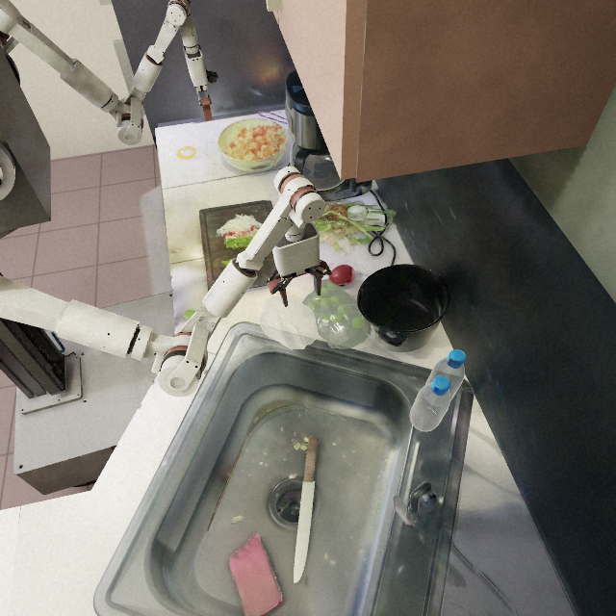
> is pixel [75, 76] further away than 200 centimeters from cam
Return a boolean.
false
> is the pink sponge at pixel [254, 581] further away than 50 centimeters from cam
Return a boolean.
true
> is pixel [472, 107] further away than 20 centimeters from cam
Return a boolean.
true
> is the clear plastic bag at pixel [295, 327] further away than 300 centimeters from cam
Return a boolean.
false
